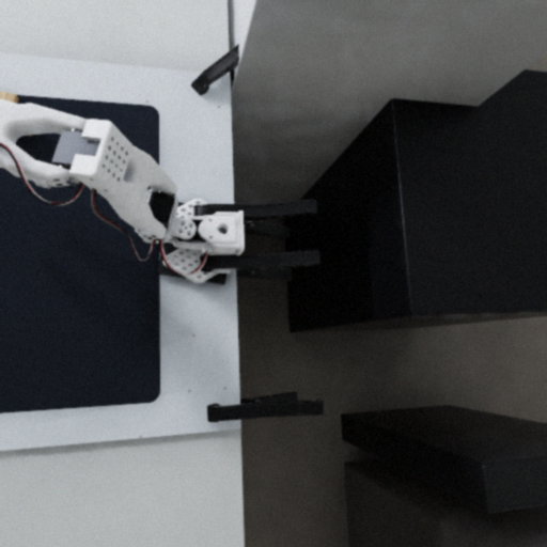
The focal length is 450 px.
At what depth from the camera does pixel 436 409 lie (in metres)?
1.385

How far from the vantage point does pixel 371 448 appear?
1.183 meters

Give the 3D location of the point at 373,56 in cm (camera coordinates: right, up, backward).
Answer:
(14.3, 31.1, -64.8)

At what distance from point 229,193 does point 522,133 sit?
560 millimetres

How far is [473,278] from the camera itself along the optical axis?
29.21 inches

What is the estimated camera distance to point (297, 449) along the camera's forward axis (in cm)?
134.4

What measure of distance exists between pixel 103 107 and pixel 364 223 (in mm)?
495

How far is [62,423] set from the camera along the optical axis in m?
0.543

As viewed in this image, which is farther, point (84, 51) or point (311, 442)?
point (311, 442)

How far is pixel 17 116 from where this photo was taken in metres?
0.369

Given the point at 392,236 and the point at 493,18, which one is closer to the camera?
the point at 493,18

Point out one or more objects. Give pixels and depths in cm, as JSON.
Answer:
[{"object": "clamp", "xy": [266, 264], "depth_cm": 59.0}]

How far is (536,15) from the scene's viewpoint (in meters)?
0.580

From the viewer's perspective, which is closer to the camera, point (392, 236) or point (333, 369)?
point (392, 236)

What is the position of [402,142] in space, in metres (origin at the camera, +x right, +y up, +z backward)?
(0.214, 0.218, -0.753)

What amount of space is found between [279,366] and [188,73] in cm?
92.9

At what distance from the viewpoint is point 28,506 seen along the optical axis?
1.727 feet

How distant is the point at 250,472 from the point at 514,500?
0.738 meters
